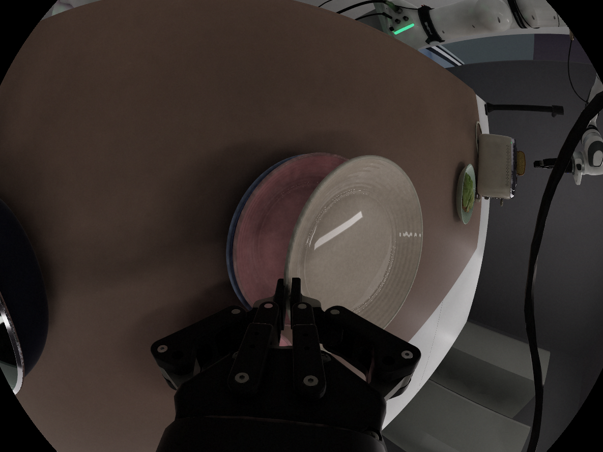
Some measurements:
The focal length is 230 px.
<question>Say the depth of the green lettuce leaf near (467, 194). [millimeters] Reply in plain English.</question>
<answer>Looks like 566 mm.</answer>
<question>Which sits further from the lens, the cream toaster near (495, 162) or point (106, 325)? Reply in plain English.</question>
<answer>The cream toaster near (495, 162), I'd say.</answer>
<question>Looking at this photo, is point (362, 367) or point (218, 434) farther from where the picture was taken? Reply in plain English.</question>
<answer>Point (362, 367) lies farther out.</answer>
